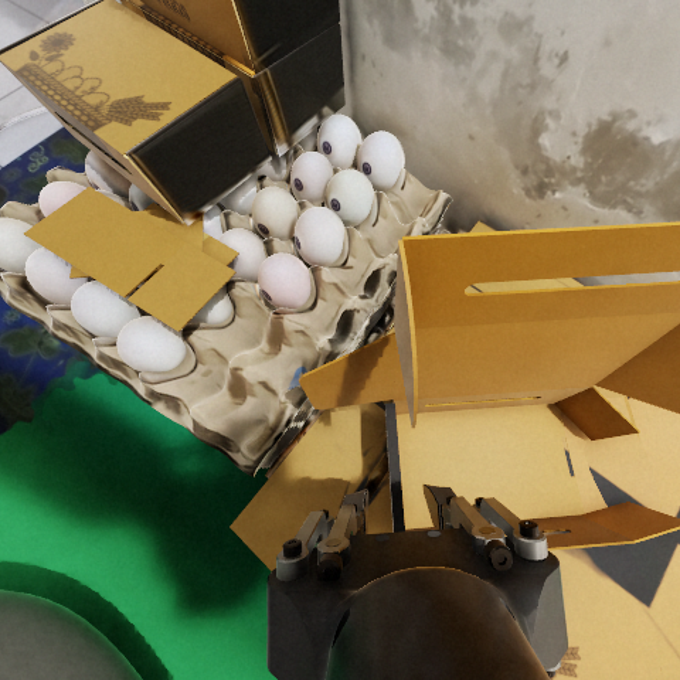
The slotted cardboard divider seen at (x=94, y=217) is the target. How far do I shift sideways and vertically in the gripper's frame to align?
left: 22.5 cm, up: 19.3 cm
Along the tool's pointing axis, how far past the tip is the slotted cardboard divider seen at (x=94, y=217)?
approximately 0.9 cm
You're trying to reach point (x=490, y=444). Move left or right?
right
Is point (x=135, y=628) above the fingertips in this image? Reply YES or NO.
NO
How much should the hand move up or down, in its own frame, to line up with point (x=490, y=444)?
up: 2.1 cm
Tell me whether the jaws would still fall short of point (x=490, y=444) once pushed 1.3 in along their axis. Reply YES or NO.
YES
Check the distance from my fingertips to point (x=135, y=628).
approximately 37.1 cm
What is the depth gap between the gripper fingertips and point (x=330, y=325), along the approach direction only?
approximately 7.1 cm
